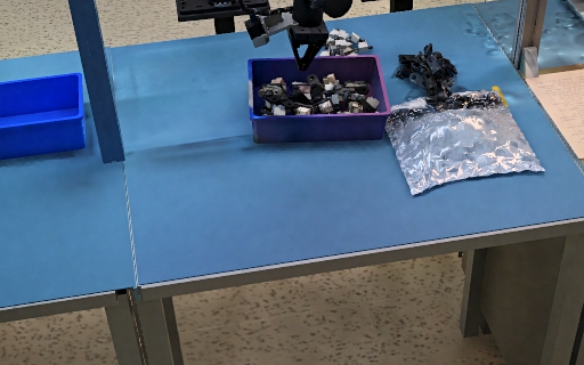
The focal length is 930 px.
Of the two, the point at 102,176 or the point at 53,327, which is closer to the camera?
the point at 102,176

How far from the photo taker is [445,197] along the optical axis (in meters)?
1.595

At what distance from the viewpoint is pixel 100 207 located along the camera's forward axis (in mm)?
1612

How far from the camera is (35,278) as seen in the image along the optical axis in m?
1.479

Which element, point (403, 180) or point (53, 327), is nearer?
point (403, 180)

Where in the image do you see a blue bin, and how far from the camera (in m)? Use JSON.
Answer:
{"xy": [50, 105], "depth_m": 1.833}

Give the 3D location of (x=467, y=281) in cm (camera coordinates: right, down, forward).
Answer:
(43.2, 24.3, 229.3)

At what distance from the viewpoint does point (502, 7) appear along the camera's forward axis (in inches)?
82.66

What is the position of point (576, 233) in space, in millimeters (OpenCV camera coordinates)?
(476, 85, 1556)

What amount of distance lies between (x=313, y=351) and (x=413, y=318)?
0.287m

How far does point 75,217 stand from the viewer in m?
1.593

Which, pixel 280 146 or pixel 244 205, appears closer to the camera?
pixel 244 205

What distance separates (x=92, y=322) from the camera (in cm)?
249.1

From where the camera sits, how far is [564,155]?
1.673m

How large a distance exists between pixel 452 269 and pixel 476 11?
0.802 metres

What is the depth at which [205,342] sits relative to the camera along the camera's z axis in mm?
2418

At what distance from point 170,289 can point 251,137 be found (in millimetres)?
398

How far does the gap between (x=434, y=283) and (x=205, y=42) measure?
971mm
